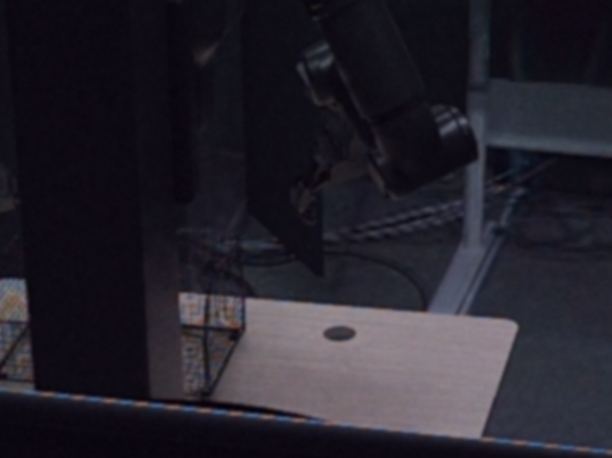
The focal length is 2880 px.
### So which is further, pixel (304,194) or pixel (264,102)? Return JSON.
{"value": "pixel (264,102)"}

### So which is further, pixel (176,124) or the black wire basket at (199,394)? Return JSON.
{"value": "black wire basket at (199,394)"}

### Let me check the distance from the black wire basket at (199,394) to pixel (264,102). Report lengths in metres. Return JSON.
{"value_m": 1.70}

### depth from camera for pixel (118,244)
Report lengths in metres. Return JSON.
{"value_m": 3.37}

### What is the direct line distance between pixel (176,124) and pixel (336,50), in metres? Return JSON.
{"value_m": 0.21}

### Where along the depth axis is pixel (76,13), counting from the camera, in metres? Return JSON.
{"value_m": 3.25}

